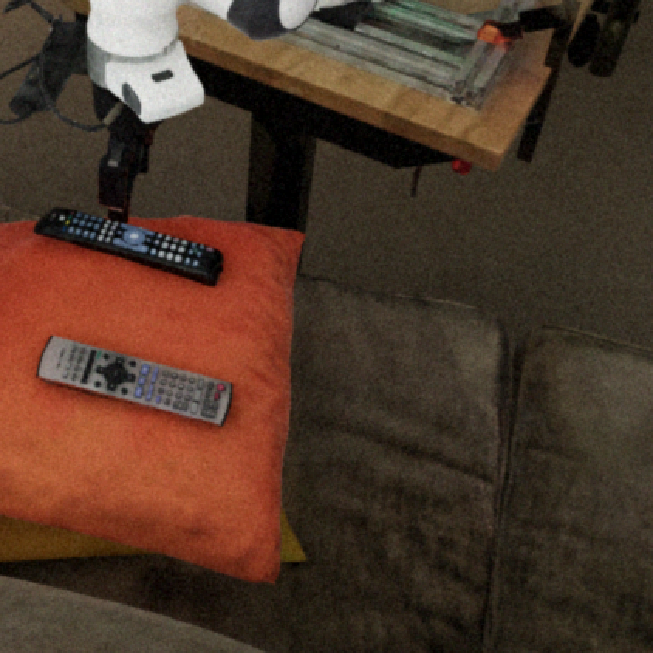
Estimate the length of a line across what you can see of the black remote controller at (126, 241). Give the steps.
True size ≈ 21.3 cm
Edge pixels: (41, 215), (222, 270)
Size in the image = √((222 − 41)² + (270 − 215)²) = 189 px
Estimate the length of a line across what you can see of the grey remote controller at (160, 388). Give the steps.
True size ≈ 19.6 cm
Edge pixels: (40, 357), (230, 407)
Size in the image = √((230 − 40)² + (407 − 357)²) = 196 px
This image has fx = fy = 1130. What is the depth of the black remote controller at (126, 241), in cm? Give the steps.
Depth = focal length × true size / size in the image = 1130 × 21.3 / 189 = 127.3 cm
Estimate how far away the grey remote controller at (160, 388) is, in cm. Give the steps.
Depth = focal length × true size / size in the image = 1130 × 19.6 / 196 = 113.0 cm
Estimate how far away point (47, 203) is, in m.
2.234
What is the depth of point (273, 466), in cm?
112.1
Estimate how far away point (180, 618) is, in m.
1.185
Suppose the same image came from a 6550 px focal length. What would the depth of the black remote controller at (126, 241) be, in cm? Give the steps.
Depth = focal length × true size / size in the image = 6550 × 21.3 / 189 = 738.2 cm
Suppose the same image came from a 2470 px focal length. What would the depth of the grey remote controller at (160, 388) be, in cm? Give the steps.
Depth = focal length × true size / size in the image = 2470 × 19.6 / 196 = 247.0 cm
